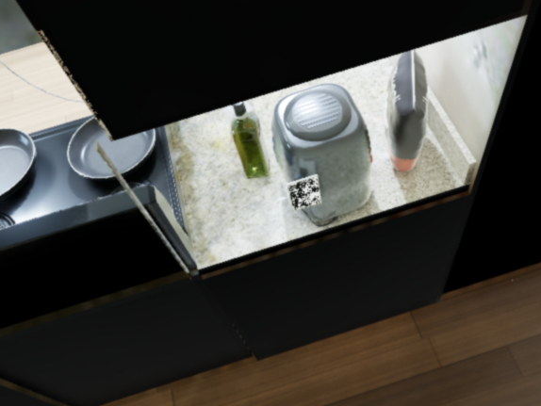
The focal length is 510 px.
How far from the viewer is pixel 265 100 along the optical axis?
1727 mm

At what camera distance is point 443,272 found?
1.911 meters

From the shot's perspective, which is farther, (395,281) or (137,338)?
(395,281)

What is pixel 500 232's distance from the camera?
70.56 inches

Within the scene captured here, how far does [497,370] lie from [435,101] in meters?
1.178

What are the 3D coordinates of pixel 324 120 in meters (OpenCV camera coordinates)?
(0.131, -0.200, 1.218)

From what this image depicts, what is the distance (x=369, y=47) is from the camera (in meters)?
0.902

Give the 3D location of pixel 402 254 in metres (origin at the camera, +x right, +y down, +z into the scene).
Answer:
(0.442, 0.173, 1.676)

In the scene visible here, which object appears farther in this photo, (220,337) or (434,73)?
(220,337)

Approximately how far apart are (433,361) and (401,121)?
120.8cm

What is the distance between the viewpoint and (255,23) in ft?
2.627

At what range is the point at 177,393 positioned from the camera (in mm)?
2159

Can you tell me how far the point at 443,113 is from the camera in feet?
4.752

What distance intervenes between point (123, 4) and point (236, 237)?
83.7 centimetres

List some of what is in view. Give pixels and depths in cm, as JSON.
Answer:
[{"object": "frying pan", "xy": [9, 160], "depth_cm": 166.5}, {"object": "dark green bottle", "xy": [241, 130], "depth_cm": 136.7}]

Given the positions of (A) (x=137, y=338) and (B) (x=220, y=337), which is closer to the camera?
(A) (x=137, y=338)

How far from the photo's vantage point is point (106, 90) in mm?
835

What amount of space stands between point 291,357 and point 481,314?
2.710 ft
